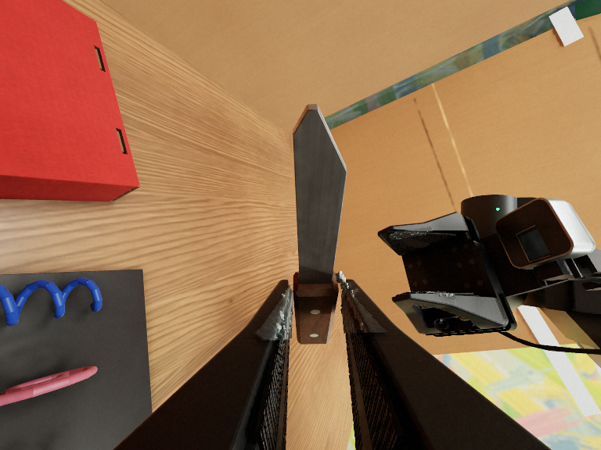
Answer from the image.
Tell me how far into the scene the knife at 318,157 sits, measured from the camera. Answer in centimetres. Round it.
5
Give me the range from the camera to the spot at pixel 93,2. Answer in centimetres. Round it.
29
camera to the spot at pixel 41,348 distance pls
Answer in centimetres. Round it.
17
